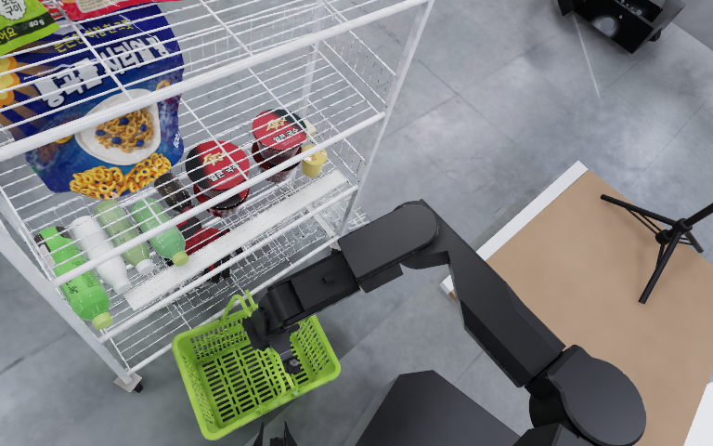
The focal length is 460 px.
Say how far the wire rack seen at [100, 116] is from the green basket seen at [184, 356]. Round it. 78 cm.
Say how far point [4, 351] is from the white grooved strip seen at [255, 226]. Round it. 74 cm.
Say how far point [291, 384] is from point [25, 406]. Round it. 69 cm.
